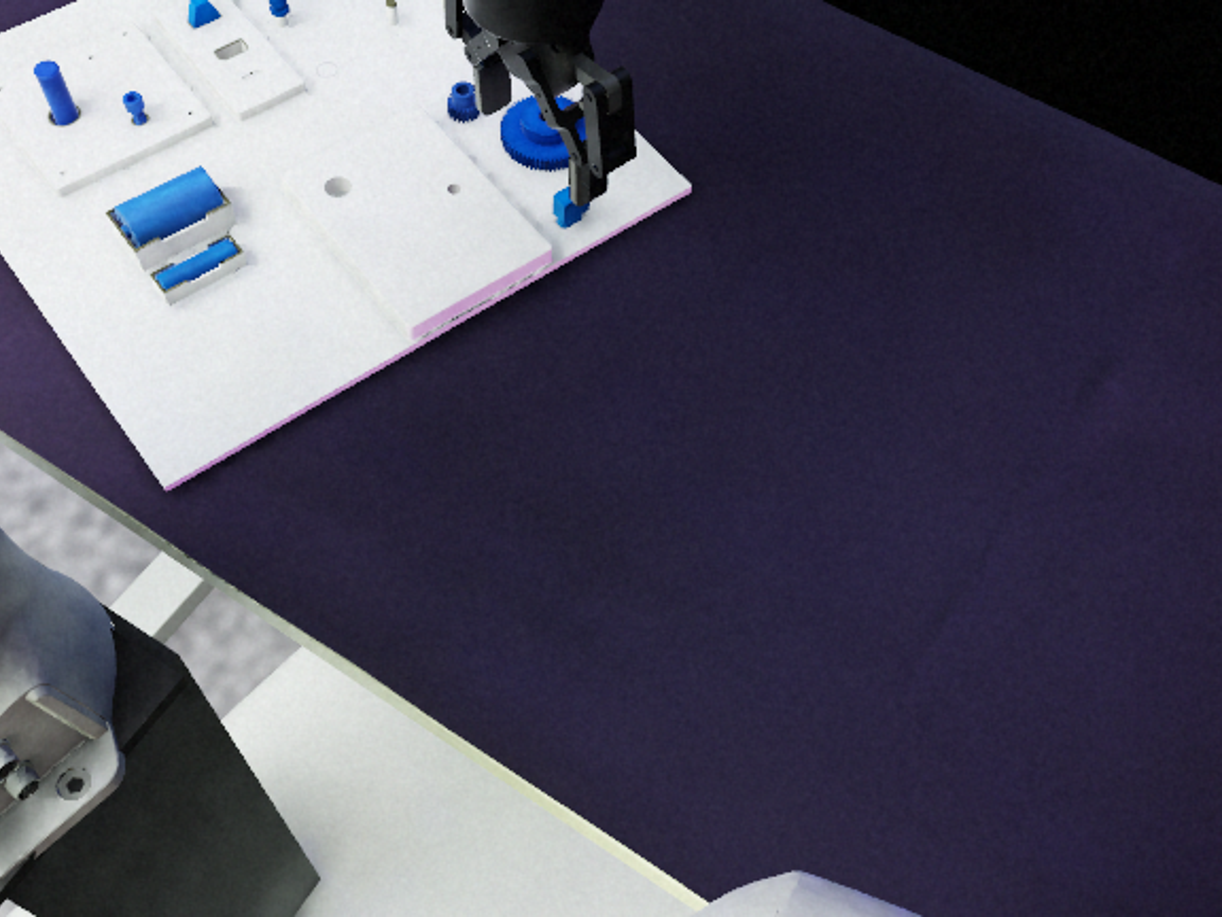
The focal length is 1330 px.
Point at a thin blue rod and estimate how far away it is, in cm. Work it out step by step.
Pixel: (208, 262)
Edge pixels: (160, 284), (235, 246)
Size in the image = sqrt((235 - 160)^2 + (284 - 246)^2) = 84 px
Physical size: about 5.0 cm
Distance = focal length * physical size / size in the image = 1330 * 5.0 / 84 = 79.2 cm
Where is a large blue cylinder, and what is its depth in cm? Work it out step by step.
Pixel: (155, 213)
Edge pixels: (123, 231), (215, 184)
Size in the image = sqrt((215 - 123)^2 + (231 - 184)^2) = 103 px
Physical size: about 6.2 cm
Distance = focal length * physical size / size in the image = 1330 * 6.2 / 103 = 80.1 cm
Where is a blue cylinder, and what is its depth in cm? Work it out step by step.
Pixel: (51, 71)
Edge pixels: (42, 61), (70, 122)
Size in the image = sqrt((70 - 42)^2 + (122 - 61)^2) = 67 px
Physical size: about 4.1 cm
Distance = focal length * physical size / size in the image = 1330 * 4.1 / 67 = 81.4 cm
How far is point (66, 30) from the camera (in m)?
0.92
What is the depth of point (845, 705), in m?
0.71
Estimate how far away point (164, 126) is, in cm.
87.0
